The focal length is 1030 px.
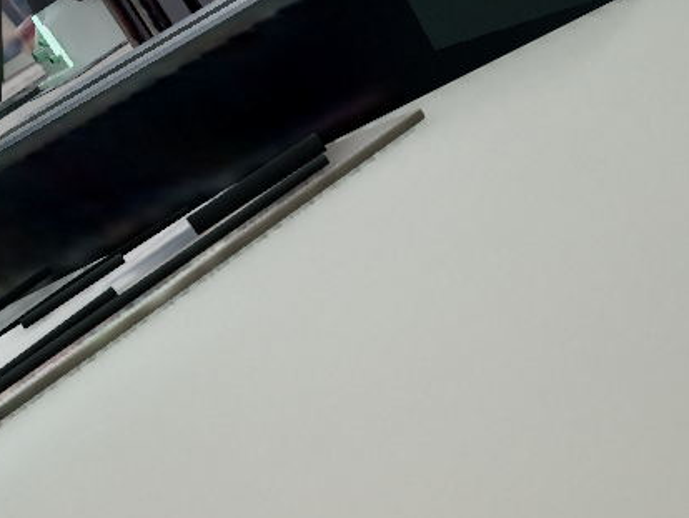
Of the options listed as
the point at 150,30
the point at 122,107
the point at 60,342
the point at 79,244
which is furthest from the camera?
the point at 150,30

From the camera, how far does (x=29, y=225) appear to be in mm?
381

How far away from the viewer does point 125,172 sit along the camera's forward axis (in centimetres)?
36.5

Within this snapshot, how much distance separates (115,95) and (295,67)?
0.07m

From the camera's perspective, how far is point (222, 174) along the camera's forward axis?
0.36 metres

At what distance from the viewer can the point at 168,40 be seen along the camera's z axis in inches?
15.48

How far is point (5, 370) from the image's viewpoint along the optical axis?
11.52 inches

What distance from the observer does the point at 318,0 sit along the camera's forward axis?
32.7 cm

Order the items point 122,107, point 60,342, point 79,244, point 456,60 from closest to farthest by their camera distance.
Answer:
point 60,342 < point 456,60 < point 122,107 < point 79,244

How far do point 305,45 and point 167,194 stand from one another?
76 mm

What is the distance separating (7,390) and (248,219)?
0.276ft

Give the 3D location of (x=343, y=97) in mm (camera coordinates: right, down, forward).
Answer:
(0, -53, 340)

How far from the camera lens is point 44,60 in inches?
63.96

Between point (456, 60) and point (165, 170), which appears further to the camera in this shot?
point (165, 170)

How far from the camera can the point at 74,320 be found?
0.30 metres

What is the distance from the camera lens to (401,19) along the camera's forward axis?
1.068 ft

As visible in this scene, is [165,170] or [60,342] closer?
[60,342]

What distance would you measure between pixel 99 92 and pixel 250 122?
0.189 ft

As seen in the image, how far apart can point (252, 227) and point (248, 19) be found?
80 millimetres

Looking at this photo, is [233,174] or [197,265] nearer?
[197,265]

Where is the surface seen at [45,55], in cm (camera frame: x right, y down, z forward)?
(-47.8, -32.5, 162.3)

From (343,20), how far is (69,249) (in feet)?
0.45

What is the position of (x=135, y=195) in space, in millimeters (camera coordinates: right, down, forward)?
(-75, -23, 368)
